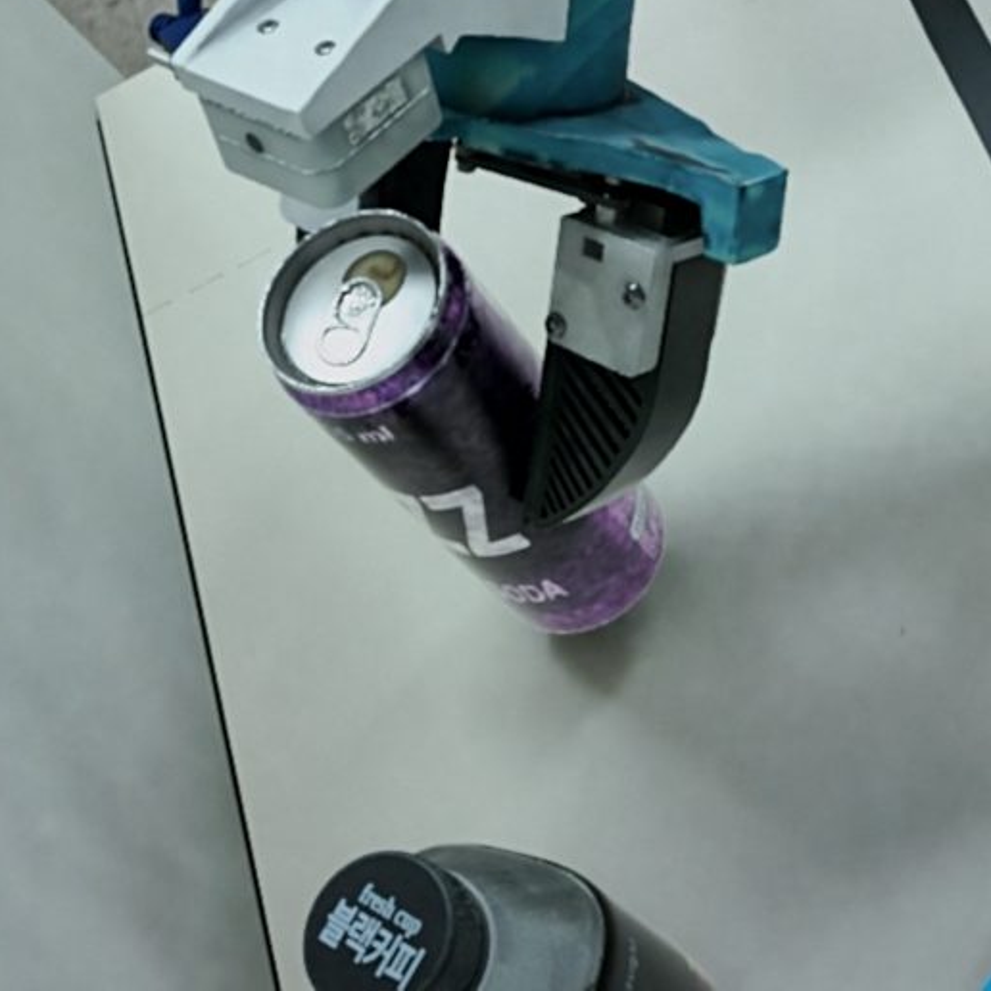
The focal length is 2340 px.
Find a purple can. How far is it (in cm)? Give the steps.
Position in the image: (335, 312)
Edge pixels: (393, 497), (538, 351)
Apparent size = sqrt((538 - 393)**2 + (497 - 351)**2) = 206 px
Physical size ~ 5.5 cm
Depth = focal length * physical size / apparent size = 2340 * 5.5 / 206 = 62.5 cm
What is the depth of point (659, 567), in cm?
72.6
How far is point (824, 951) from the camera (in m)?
0.653
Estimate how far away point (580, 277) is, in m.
0.587
